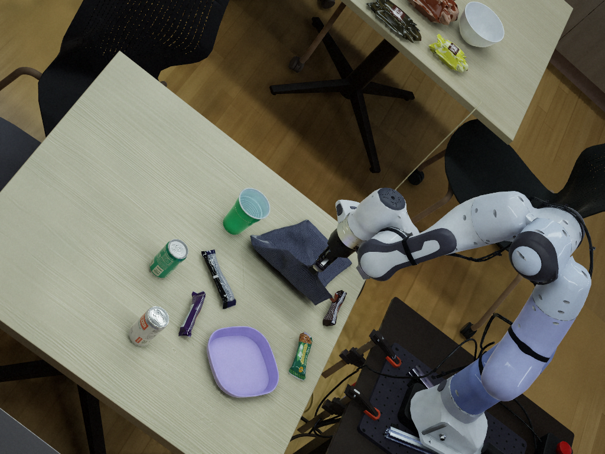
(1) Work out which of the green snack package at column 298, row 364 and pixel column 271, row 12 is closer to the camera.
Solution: The green snack package at column 298, row 364
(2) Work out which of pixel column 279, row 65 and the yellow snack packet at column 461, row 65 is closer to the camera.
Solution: The yellow snack packet at column 461, row 65
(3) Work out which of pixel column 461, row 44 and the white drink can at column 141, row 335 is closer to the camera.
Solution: The white drink can at column 141, row 335
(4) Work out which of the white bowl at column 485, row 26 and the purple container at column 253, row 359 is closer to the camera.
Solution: The purple container
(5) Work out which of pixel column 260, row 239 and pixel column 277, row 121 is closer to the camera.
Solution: Pixel column 260, row 239
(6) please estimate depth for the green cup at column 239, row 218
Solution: About 10.4 ft
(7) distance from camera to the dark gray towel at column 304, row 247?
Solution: About 11.0 ft
